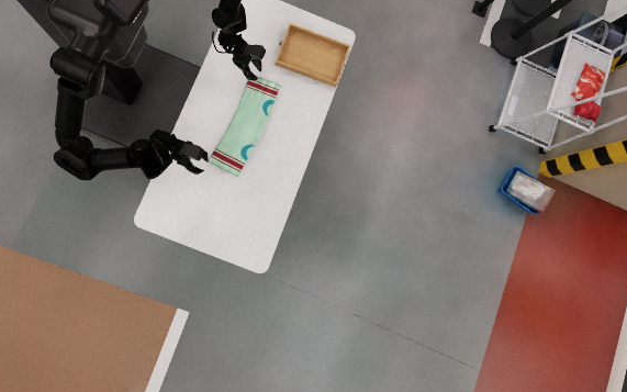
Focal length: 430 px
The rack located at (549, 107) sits 2.50 m from the camera.
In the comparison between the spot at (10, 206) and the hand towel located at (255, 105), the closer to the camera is the hand towel located at (255, 105).
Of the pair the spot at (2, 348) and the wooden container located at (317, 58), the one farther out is the spot at (2, 348).
